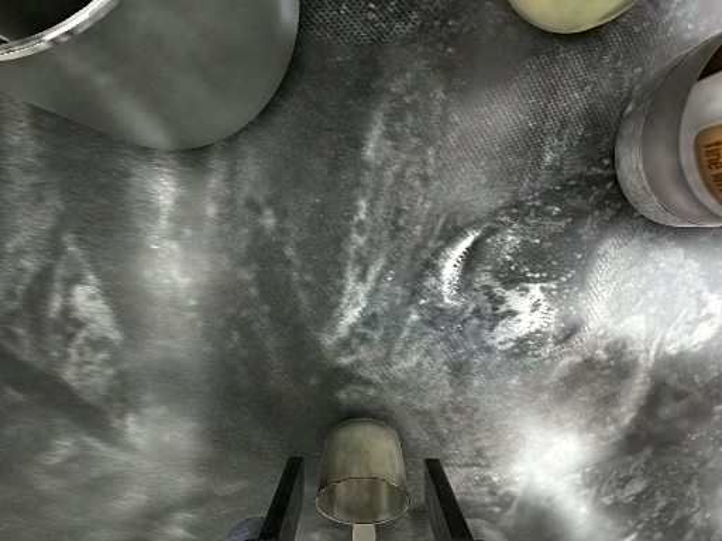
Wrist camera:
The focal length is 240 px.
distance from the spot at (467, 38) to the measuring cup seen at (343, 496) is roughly 22.1 centimetres
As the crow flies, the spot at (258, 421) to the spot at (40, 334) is 12.3 centimetres.
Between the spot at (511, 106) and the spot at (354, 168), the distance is 7.5 centimetres.
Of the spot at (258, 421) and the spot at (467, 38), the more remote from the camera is the spot at (258, 421).
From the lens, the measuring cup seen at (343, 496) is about 12.1 centimetres away.
